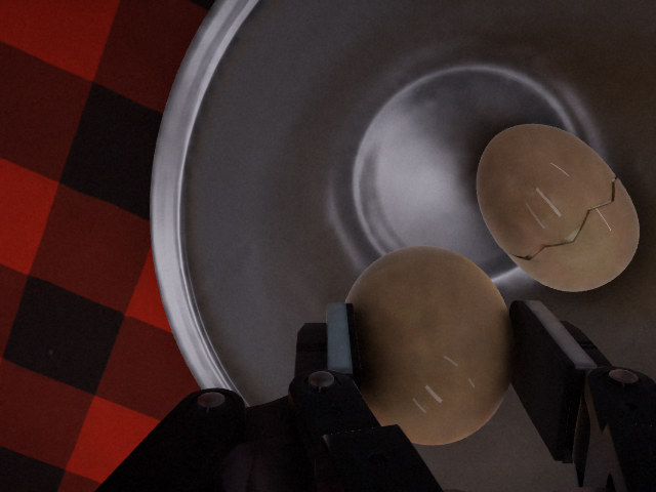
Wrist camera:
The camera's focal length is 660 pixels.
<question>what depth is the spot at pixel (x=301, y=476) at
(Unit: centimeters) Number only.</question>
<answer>11.7</answer>
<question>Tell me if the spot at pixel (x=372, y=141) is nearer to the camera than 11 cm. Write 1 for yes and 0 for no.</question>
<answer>0</answer>
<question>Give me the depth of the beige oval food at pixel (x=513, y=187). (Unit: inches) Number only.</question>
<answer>8.2</answer>
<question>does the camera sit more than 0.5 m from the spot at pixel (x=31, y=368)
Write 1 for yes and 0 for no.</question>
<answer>0</answer>
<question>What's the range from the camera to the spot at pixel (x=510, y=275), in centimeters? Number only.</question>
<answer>25.9</answer>
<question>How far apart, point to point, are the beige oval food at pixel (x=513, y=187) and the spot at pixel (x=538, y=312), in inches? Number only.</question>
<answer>2.6</answer>
